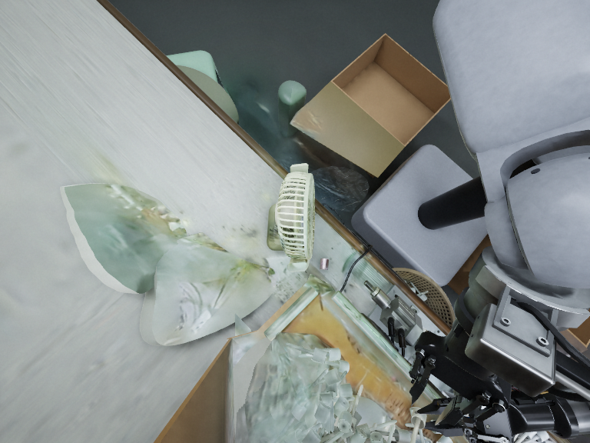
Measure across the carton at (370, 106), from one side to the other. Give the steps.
True size ≈ 46.8 cm
Opposite edges: (337, 75), (408, 142)
Size in pixels = √((408 - 337)² + (142 - 75)²) = 98 px
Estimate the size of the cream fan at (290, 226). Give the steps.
True size ≈ 20.7 cm
Opposite edges: (288, 270), (294, 164)
Size in pixels = √((294 - 288)² + (270 - 164)²) = 106 px
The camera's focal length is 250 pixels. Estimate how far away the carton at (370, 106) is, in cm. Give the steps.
Distance = focal length · true size / size in pixels = 250 · 46.8 / 98 = 119.4 cm
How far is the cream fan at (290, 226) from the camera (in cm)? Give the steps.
Distance = focal length · true size / size in pixels = 250 · 20.7 / 106 = 48.8 cm
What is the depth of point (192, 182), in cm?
63.4
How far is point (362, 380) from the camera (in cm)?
47.2
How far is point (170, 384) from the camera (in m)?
0.542
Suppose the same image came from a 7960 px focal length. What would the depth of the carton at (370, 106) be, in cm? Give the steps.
Distance = focal length · true size / size in pixels = 7960 · 46.8 / 98 = 3801.3 cm
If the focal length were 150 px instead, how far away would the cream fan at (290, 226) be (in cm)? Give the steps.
Distance = focal length · true size / size in pixels = 150 · 20.7 / 106 = 29.3 cm
